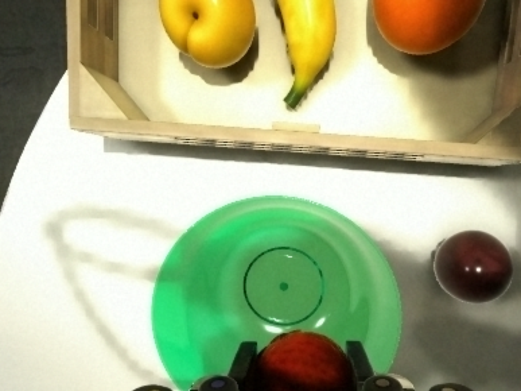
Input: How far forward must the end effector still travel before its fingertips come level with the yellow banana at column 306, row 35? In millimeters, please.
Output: 105 mm
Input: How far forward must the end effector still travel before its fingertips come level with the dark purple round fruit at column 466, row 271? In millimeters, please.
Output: 97 mm
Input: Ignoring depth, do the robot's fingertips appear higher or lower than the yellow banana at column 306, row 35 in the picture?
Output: lower
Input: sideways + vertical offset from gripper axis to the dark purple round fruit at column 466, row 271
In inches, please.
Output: right by 4.4 in; up by 0.8 in
